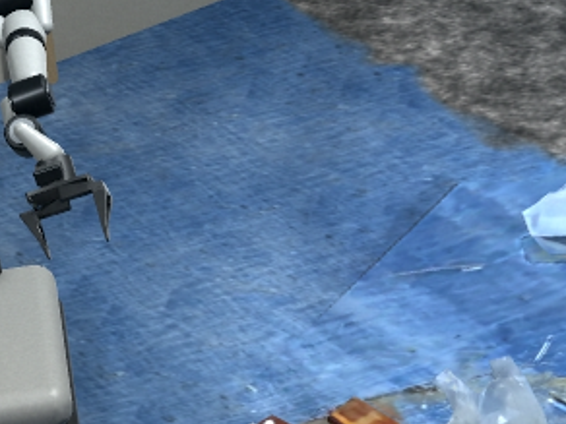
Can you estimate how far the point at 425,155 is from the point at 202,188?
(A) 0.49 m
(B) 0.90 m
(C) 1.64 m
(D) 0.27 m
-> A
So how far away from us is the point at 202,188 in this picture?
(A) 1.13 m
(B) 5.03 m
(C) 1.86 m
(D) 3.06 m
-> B
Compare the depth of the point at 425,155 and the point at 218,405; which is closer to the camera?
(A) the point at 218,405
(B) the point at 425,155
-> A
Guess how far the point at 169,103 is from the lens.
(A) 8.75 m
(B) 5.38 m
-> B
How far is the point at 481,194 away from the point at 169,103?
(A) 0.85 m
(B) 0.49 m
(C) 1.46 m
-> A
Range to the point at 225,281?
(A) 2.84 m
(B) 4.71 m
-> B
